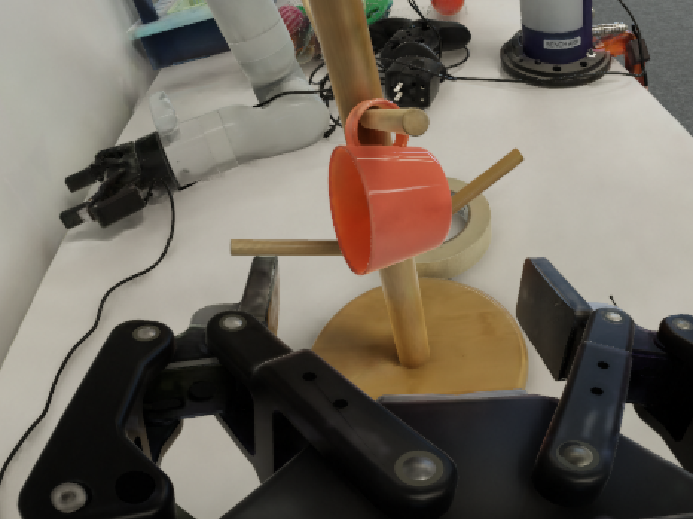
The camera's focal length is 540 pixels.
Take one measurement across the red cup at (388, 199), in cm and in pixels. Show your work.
Physical size ≈ 7.0 cm
Opposite edges: (357, 105), (408, 258)
Size in the image = √((408 - 357)² + (258 - 105)²) = 161 px
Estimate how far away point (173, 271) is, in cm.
54.2
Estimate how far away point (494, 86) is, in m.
0.67
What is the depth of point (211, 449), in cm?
36.4
